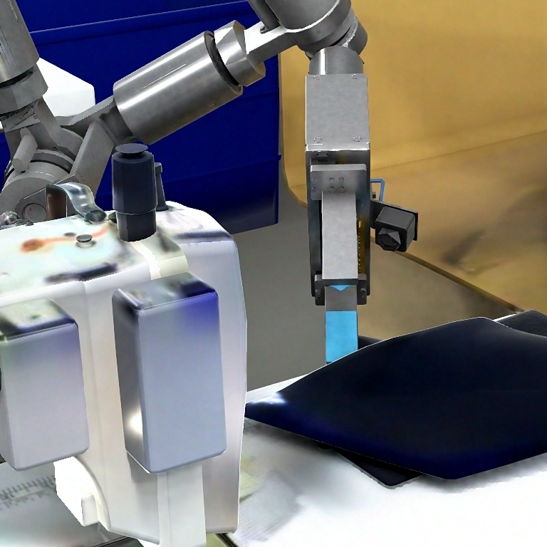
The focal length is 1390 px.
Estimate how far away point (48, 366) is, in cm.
55.1
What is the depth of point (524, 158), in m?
1.40
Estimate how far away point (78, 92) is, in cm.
181.7
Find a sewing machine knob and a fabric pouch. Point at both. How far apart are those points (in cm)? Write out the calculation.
Sewing machine knob: pixel (127, 162), depth ≈ 59.3 cm
Fabric pouch: pixel (410, 412), depth ≈ 87.7 cm
Difference in the image plane ≈ 20.2 cm
Depth difference = 87.7 - 59.3 = 28.4 cm
Total distance = √(difference in the image plane² + depth difference²) = √(20.2² + 28.4²) = 34.9 cm
